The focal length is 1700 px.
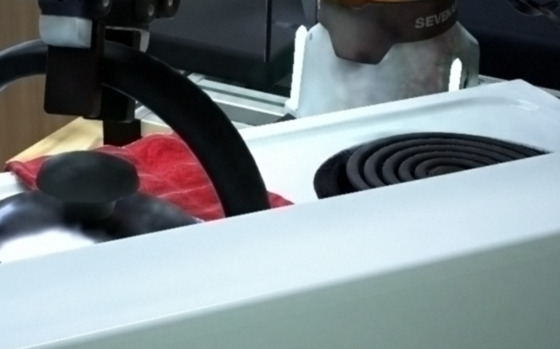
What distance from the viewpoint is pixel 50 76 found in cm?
65.2

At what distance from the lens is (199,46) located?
64.85 inches

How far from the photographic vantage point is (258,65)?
1.623 m

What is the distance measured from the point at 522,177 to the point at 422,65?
0.964 metres

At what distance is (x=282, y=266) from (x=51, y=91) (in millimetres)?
232

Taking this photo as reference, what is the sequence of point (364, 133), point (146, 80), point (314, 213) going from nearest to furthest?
1. point (314, 213)
2. point (146, 80)
3. point (364, 133)

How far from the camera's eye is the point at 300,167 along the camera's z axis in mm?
1137

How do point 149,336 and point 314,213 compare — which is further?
point 314,213

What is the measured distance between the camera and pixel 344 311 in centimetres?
44.0

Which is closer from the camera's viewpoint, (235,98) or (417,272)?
(417,272)

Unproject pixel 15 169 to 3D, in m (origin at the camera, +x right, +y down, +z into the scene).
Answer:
(-0.170, -0.003, 1.085)

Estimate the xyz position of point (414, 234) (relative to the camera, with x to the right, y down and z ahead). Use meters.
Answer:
(0.037, 0.017, 0.467)

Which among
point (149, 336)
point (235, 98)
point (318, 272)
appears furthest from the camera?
point (235, 98)

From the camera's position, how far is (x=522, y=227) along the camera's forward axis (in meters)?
0.473

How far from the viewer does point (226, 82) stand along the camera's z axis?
1.714 m

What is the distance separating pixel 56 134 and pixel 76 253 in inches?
46.87

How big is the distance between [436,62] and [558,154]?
947mm

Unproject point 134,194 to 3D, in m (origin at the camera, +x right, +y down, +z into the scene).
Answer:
(-0.061, 0.009, 0.713)

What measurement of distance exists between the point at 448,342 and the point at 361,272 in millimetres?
38

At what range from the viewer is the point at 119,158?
0.689m

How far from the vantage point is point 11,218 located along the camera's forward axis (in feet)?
2.244

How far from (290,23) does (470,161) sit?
606 millimetres

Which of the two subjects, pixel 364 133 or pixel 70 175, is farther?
pixel 364 133
